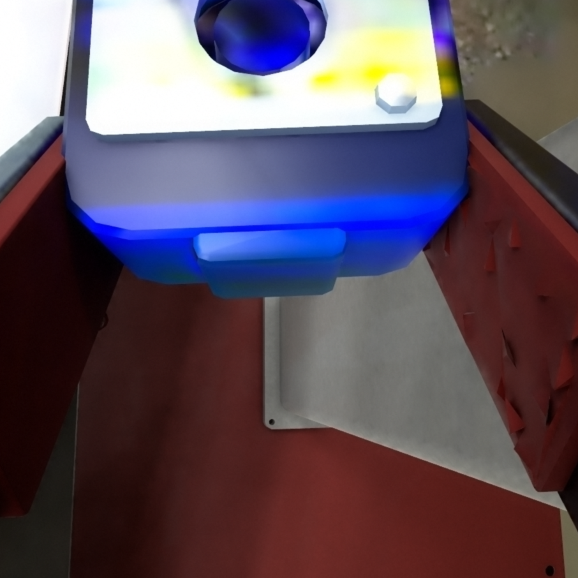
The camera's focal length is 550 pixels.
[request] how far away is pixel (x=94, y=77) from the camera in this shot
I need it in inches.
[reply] 2.4 inches
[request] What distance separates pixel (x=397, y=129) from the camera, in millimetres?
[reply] 61 millimetres
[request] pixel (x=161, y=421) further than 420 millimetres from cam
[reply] yes
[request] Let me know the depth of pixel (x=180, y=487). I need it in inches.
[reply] 23.4 inches
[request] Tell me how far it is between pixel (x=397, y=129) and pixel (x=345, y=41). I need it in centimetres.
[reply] 1.2 centimetres
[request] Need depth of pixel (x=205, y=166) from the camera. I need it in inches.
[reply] 2.3 inches
